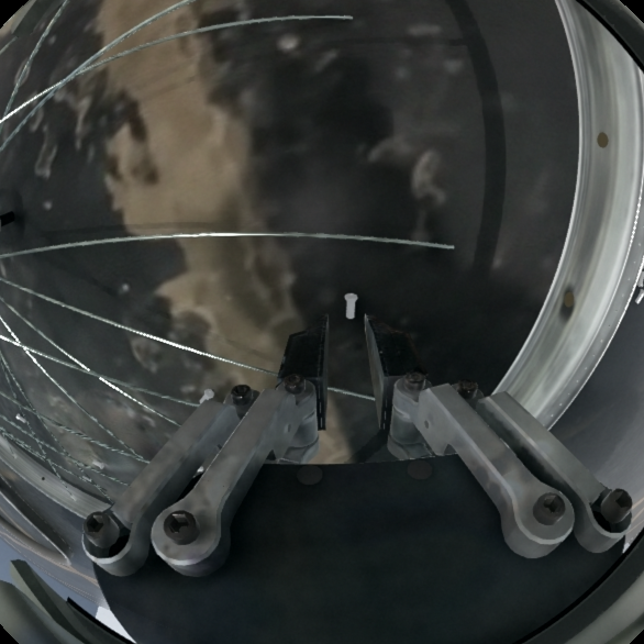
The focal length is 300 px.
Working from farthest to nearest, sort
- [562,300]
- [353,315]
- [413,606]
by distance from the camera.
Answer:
1. [353,315]
2. [562,300]
3. [413,606]

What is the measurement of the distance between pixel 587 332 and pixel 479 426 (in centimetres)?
5.3

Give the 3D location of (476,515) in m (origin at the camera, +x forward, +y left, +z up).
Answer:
(0.037, -0.025, -0.031)

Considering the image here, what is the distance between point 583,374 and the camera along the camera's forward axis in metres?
0.07

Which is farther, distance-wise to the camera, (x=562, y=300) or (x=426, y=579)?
(x=562, y=300)

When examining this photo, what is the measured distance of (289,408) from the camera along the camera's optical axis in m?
0.06

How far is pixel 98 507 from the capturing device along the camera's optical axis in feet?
0.74

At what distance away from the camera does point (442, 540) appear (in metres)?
0.04

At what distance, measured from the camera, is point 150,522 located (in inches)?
1.37

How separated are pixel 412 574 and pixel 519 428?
0.107 ft

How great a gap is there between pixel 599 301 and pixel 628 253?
0.02m

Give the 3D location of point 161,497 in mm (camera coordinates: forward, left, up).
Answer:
(38, 26, -28)

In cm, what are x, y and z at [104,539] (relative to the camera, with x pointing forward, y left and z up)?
(2.6, 3.0, -3.0)

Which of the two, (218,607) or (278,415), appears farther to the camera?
(278,415)

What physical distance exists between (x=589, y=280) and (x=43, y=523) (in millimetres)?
772

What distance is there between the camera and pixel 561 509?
27mm

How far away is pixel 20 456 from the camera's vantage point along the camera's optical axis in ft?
0.68

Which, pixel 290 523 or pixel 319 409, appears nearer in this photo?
pixel 290 523

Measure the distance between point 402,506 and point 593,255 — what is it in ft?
0.27

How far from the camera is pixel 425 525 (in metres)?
0.04

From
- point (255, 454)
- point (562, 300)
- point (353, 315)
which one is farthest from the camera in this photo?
point (353, 315)

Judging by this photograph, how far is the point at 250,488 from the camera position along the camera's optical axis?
1.84 inches

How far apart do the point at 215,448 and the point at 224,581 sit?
0.097 feet
